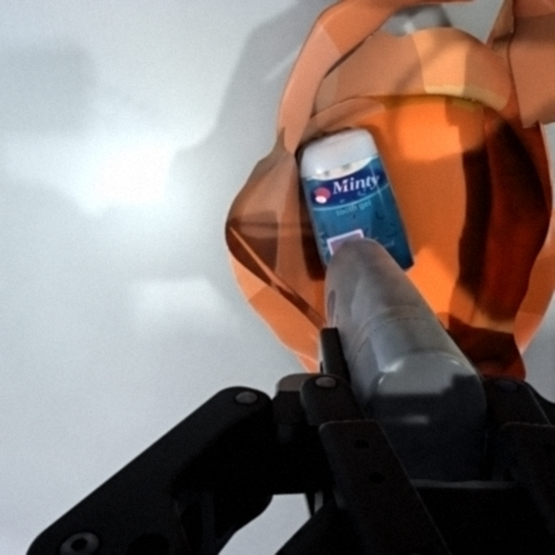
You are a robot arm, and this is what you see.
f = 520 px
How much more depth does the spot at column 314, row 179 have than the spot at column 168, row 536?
22.9 centimetres

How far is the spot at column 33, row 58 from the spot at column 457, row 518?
35.2 centimetres

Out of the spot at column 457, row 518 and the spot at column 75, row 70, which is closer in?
the spot at column 457, row 518

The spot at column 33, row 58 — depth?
32.5 centimetres

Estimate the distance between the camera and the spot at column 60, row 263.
36.3 centimetres

